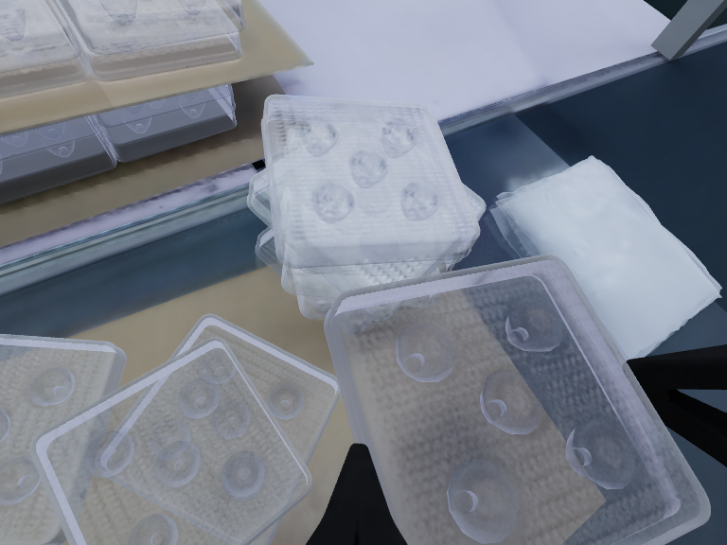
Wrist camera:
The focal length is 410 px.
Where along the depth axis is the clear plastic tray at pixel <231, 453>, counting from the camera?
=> 21.0 cm
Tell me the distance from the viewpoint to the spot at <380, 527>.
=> 8.7 cm
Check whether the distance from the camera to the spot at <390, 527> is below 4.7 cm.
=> no
